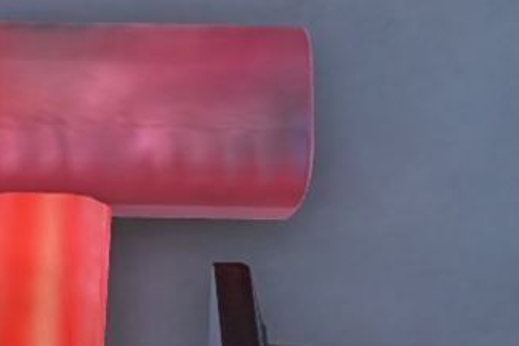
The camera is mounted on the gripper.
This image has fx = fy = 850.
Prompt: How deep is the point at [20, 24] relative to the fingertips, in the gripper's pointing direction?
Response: 1.6 centimetres

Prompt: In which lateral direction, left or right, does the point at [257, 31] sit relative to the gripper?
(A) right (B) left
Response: A

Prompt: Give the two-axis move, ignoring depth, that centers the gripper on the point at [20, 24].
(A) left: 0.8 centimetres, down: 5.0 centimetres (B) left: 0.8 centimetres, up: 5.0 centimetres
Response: B

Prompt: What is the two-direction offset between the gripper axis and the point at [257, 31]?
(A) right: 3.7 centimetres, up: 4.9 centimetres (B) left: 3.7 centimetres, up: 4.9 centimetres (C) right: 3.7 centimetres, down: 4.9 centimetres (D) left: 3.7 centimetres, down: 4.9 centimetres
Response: A

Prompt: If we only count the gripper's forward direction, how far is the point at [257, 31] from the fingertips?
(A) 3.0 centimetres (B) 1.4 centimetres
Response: B

